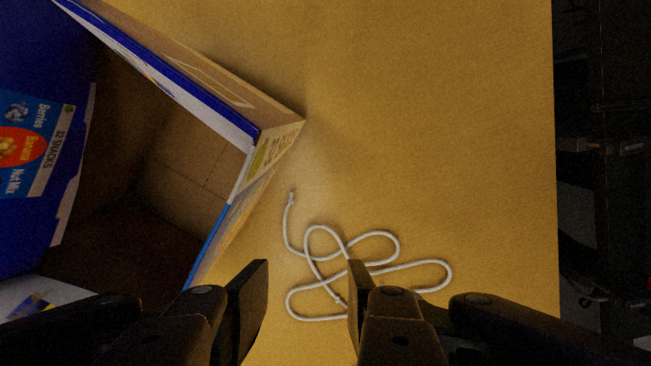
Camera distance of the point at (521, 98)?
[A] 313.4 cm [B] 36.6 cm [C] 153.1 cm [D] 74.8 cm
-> [B] 36.6 cm
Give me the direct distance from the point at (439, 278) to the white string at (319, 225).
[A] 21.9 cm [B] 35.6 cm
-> [A] 21.9 cm
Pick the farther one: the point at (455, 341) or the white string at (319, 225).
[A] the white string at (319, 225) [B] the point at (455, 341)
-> [A] the white string at (319, 225)
